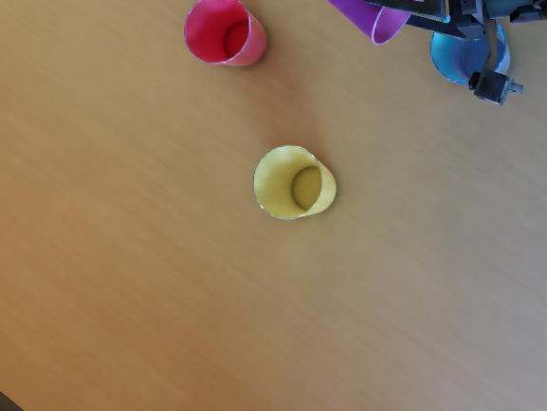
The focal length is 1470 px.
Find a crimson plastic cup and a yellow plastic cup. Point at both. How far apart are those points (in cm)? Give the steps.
Crimson plastic cup: at (222, 30), depth ≈ 163.5 cm
Yellow plastic cup: at (277, 173), depth ≈ 155.7 cm
Offset in the image plane ≈ 16.5 cm
Depth offset = 163.5 − 155.7 = 7.8 cm
Straight-line distance = √(offset in the image plane² + depth offset²) = √(16.5² + 7.8²) = 18.3 cm
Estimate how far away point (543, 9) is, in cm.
130.1
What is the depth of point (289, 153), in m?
1.534
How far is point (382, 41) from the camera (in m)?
1.363
